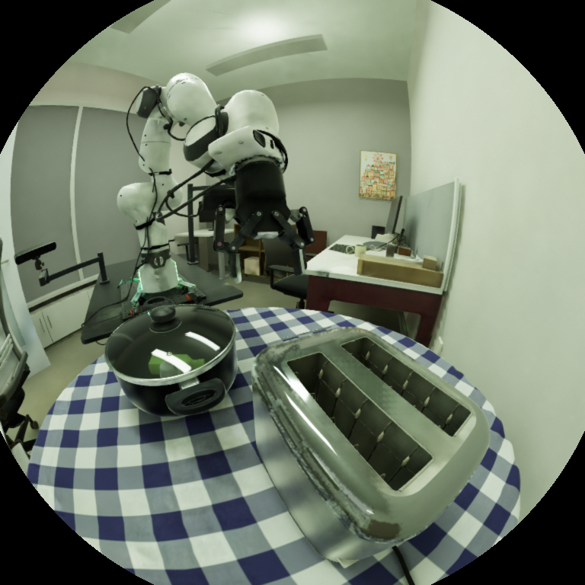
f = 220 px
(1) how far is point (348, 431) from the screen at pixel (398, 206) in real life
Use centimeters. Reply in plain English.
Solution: roughly 188.0 centimeters
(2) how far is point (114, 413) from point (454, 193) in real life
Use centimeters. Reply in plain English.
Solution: roughly 138.4 centimeters
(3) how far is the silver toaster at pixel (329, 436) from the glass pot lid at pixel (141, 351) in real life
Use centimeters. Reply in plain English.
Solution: roughly 28.9 centimeters
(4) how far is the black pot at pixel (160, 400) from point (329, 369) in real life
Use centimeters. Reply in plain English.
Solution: roughly 24.6 centimeters
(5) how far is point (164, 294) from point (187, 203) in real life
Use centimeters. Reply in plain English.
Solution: roughly 61.0 centimeters
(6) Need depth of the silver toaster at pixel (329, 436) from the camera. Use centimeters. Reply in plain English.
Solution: Close to 11.3 centimeters.
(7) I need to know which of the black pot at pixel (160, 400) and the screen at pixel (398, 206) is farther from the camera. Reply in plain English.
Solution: The farther one is the screen.
